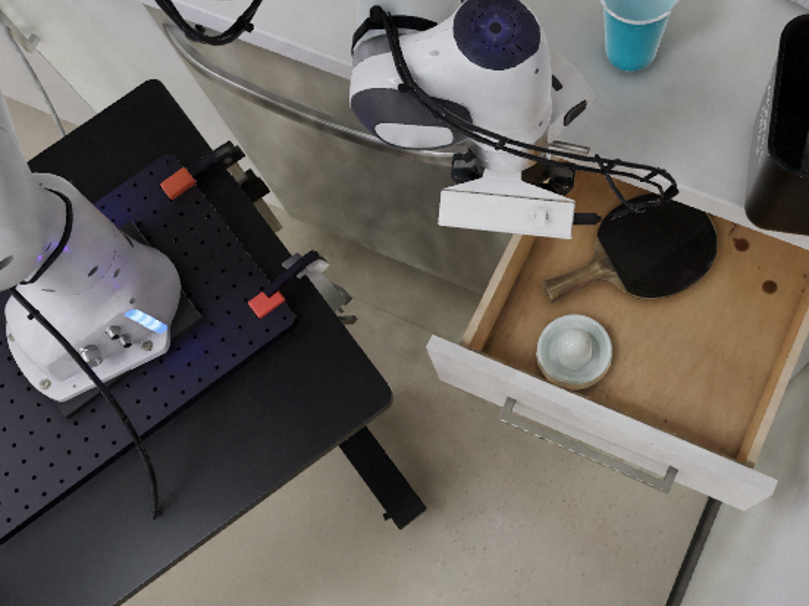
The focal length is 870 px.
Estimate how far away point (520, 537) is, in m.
1.83
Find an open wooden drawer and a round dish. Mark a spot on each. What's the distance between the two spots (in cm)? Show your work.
Open wooden drawer: at (724, 383), depth ~ 116.7 cm
Round dish: at (567, 347), depth ~ 113.6 cm
Gap in the image plane ~ 21.9 cm
Depth gap = 116.7 - 113.6 = 3.1 cm
Total distance = sqrt(gap in the image plane**2 + depth gap**2) = sqrt(21.9**2 + 3.1**2) = 22.1 cm
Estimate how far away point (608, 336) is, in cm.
117.4
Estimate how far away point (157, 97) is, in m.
1.19
